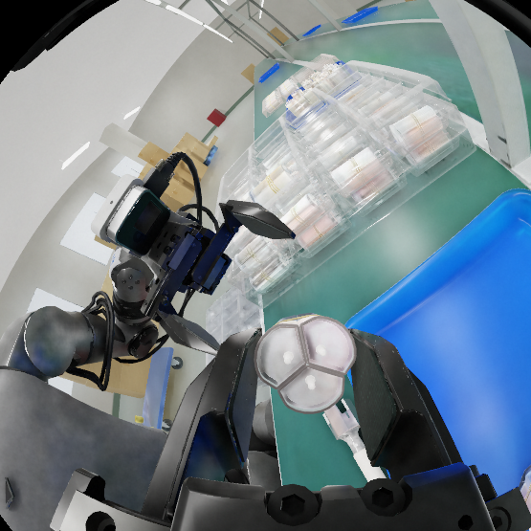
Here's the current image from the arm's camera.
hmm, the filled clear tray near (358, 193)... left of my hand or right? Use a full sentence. The lateral correction needed for the filled clear tray near (358, 193) is to the right.
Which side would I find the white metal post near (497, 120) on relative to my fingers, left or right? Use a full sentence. In this image, the white metal post near (497, 120) sits on the gripper's right.
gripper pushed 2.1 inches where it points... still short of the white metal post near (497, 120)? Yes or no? Yes.
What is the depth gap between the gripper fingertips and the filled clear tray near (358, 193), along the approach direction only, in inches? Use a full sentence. The filled clear tray near (358, 193) lies ahead of the gripper tips, along the gripper axis, by 8.5 inches.
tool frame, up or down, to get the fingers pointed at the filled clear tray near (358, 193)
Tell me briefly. Shift up.
